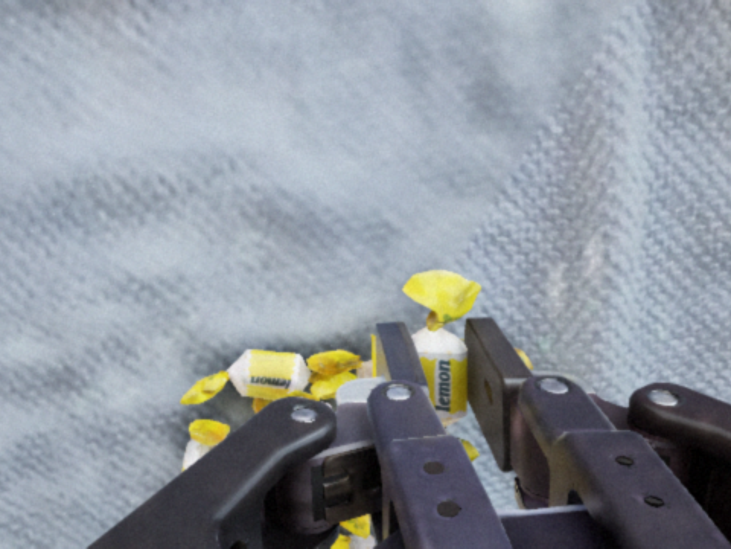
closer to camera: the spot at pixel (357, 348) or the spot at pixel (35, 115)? The spot at pixel (35, 115).
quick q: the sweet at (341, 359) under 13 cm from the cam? No.
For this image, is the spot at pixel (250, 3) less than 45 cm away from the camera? Yes.
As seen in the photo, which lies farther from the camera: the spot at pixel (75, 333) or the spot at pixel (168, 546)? The spot at pixel (75, 333).
